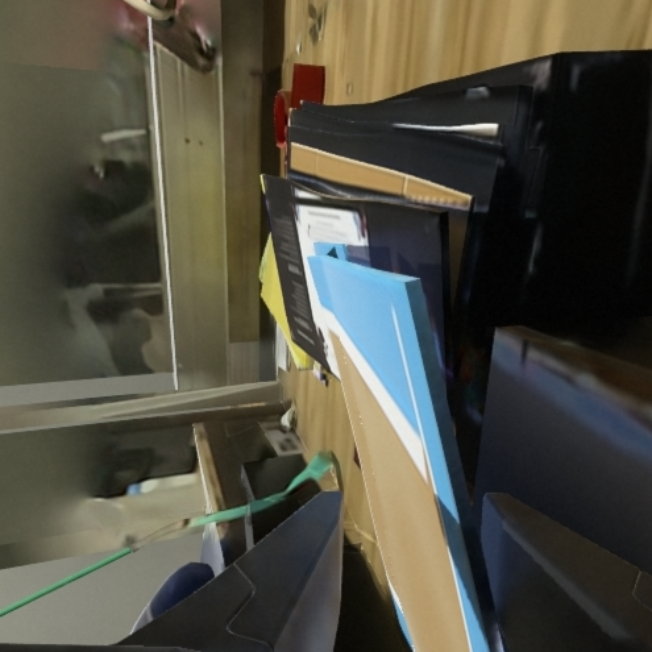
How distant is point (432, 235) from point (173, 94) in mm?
883

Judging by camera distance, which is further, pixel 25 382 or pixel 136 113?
pixel 25 382

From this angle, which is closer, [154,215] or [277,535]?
[277,535]

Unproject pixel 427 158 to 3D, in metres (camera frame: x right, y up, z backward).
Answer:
(0.066, 0.108, -0.358)

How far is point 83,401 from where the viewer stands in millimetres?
1159

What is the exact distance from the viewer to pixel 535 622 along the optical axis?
7.5cm

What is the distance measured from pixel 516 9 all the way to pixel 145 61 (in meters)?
0.845

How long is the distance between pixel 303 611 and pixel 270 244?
3.547 ft

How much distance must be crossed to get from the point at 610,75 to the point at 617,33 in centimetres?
9.0

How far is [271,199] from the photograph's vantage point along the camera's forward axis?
2.151 ft

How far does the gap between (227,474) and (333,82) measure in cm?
66.9

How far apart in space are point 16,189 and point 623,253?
3.672ft

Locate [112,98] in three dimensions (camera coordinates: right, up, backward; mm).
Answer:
(-405, 432, -1082)

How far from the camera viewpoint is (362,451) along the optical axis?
300 millimetres

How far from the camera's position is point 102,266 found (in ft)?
3.938

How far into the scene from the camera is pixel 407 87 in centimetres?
61.0

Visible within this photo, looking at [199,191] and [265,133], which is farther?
[265,133]

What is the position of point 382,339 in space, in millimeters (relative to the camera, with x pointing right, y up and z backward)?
(12, -3, -117)

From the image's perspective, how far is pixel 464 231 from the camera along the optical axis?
12.33 inches

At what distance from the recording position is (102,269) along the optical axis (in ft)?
3.945

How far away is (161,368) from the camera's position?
1.335 meters

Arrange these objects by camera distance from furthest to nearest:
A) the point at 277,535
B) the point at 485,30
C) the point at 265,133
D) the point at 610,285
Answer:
the point at 265,133
the point at 485,30
the point at 610,285
the point at 277,535

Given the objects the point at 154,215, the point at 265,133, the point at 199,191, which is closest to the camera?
the point at 199,191
